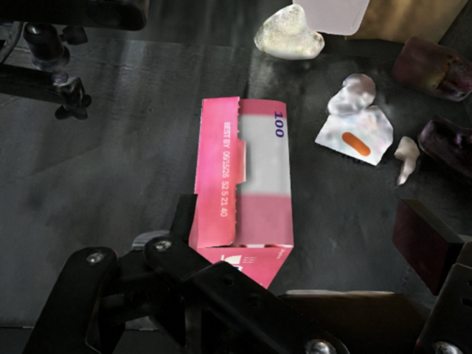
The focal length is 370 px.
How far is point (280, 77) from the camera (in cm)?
51.8
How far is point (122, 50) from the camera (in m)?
0.52
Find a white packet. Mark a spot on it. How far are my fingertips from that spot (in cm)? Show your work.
Where the fingertips would meet: at (292, 204), depth ≈ 17.3 cm
White packet: at (349, 112), depth ≈ 48.2 cm
Forward = object depth - fingertip depth = 48.2 - 17.3 = 30.9 cm
Right of the fingertips ≈ 12.2 cm
Down from the fingertips ≈ -9.6 cm
Distance = √(forward² + right² + down²) = √(30.9² + 12.2² + (-9.6)²) = 34.6 cm
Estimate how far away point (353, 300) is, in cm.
9.6
